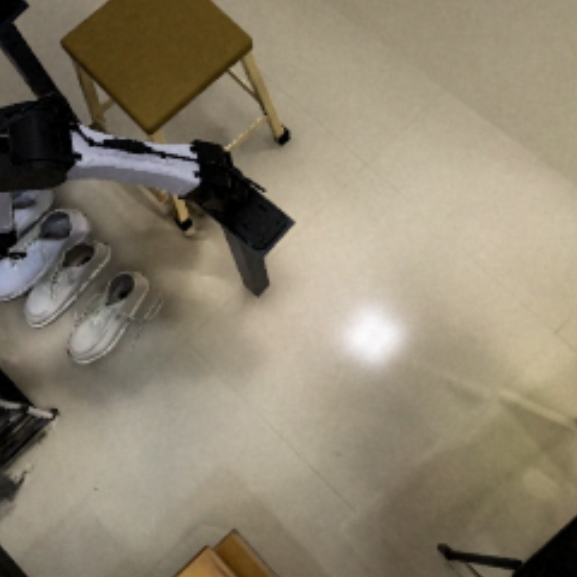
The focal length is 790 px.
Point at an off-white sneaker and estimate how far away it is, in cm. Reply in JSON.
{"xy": [78, 277], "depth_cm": 175.8}
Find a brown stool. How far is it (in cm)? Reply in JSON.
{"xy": [138, 32], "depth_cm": 148.4}
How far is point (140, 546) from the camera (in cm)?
166.8
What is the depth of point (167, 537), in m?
1.671
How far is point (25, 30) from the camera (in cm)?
201.5
